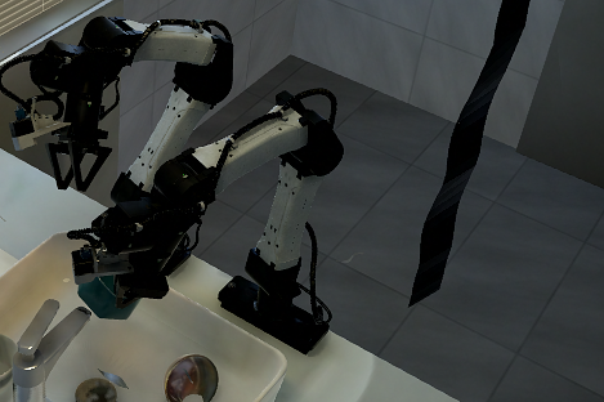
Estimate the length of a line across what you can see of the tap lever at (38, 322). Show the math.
True size ~ 9.7 cm
Endpoints: (21, 358), (51, 298)
Apparent size = sqrt((51 - 21)**2 + (358 - 298)**2) = 67 px
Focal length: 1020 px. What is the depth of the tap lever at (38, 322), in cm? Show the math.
Distance from the camera = focal length * true size / apparent size = 1020 * 9.7 / 67 = 147.7 cm
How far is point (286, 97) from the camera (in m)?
1.57
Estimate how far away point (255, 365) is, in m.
1.66
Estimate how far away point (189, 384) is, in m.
1.66
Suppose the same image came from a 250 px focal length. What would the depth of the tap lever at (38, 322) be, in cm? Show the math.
Distance from the camera = focal length * true size / apparent size = 250 * 9.7 / 67 = 36.2 cm
